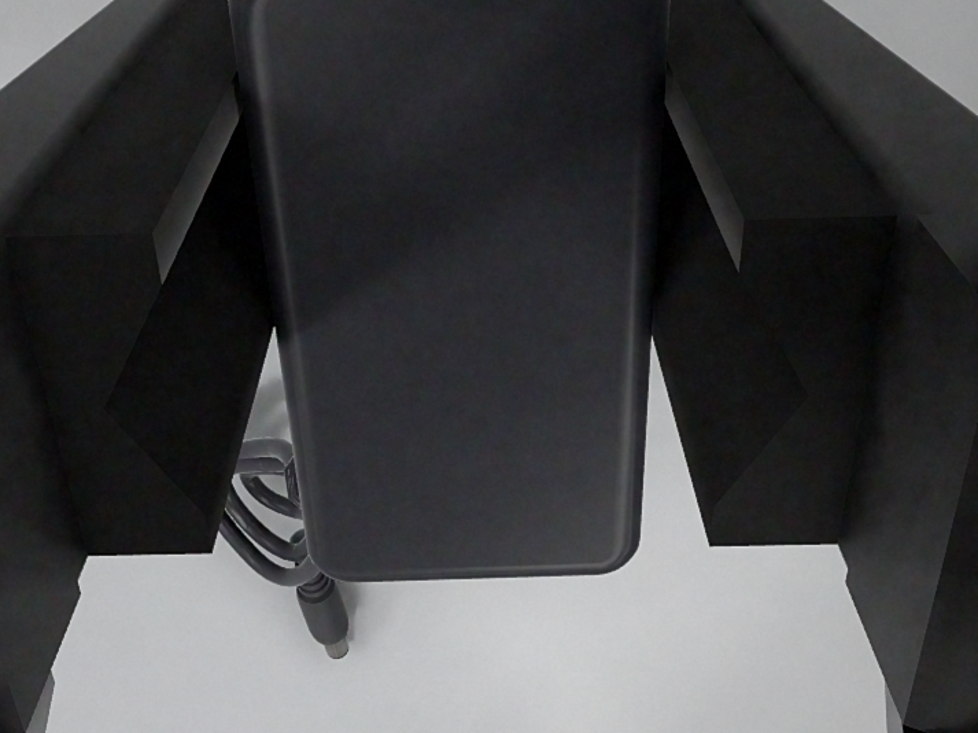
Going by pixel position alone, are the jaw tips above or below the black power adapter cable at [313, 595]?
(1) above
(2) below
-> (1)
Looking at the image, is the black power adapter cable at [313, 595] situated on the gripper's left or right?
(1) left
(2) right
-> (1)
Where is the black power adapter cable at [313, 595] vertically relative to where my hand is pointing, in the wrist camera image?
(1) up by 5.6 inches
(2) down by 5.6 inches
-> (2)
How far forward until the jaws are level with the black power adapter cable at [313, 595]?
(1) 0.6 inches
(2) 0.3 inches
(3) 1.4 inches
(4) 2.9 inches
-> (4)
